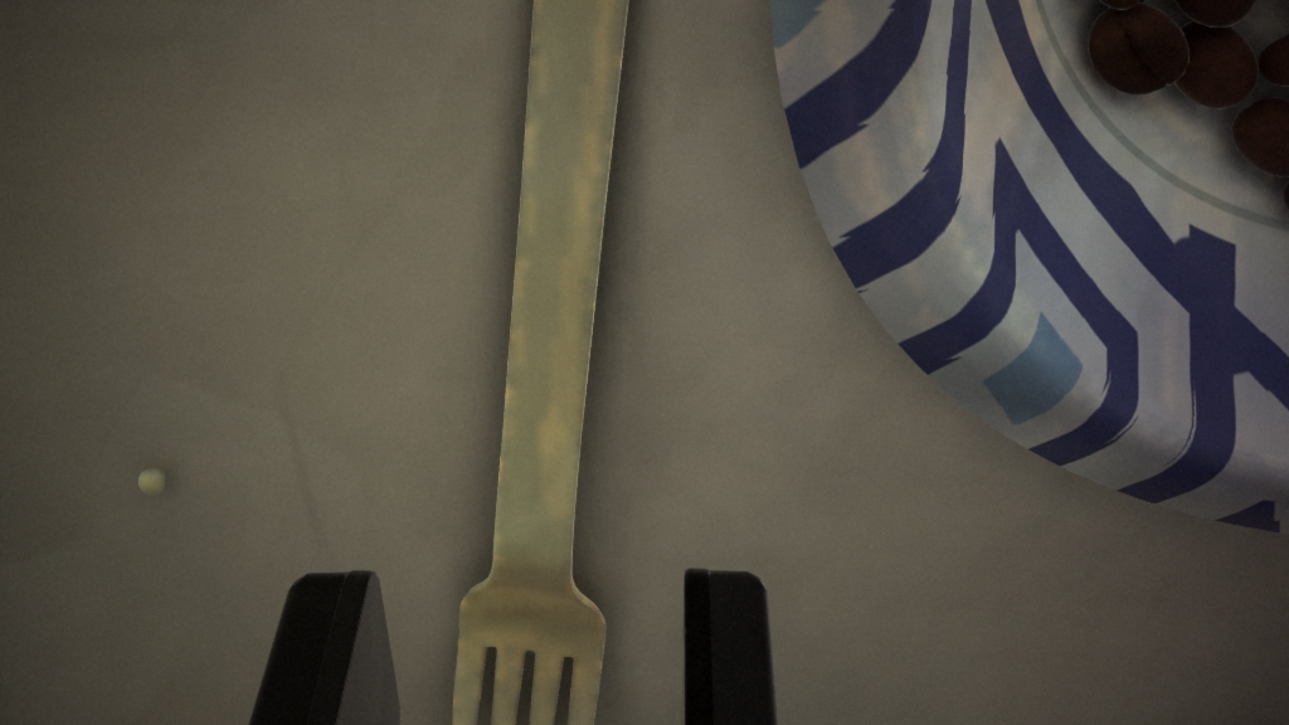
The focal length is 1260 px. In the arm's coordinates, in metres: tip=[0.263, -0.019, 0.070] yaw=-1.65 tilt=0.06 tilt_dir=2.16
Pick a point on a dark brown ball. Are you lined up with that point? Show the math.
Dark brown ball: at (1157, 54)
Where the gripper would land: (589, 256)
Gap right in the image ≈ 0.060 m
Gap up in the image ≈ 0.026 m
Image right, in the arm's axes = (cos(yaw), sin(yaw)) = (cos(-1.65), sin(-1.65)) = (-0.079, -0.997)
Image up, in the arm's axes = (-sin(yaw), cos(yaw)) = (0.997, -0.079)
Move = gap right × image right + gap up × image up = 0.060 × (-0.079, -0.997) + 0.026 × (0.997, -0.079) = (0.021, -0.062) m
New position = tip + move = (0.263, -0.019) + (0.021, -0.062) = (0.284, -0.081) m
Distance to move = √(0.021² + (-0.062)²) = 0.065 m
Lined up (within 0.02 m)? 0.065 ≥ 0.02, so no
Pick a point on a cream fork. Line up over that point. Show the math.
Cream fork: at (531, 597)
Where the gripper would land: (589, 256)
Gap right in the image ≈ -0.011 m
Gap up in the image ≈ -0.063 m
Image right, in the arm's axes = (cos(yaw), sin(yaw)) = (cos(-1.65), sin(-1.65)) = (-0.079, -0.997)
Image up, in the arm's axes = (-sin(yaw), cos(yaw)) = (0.997, -0.079)
Move = gap right × image right + gap up × image up = -0.011 × (-0.079, -0.997) + (-0.063) × (0.997, -0.079) = (-0.062, 0.016) m
New position = tip + move = (0.263, -0.019) + (-0.062, 0.016) = (0.201, -0.003) m
Distance to move = √((-0.062)² + 0.016²) = 0.064 m
Lined up before the move (within 0.02 m)? 0.064 ≥ 0.02, so no
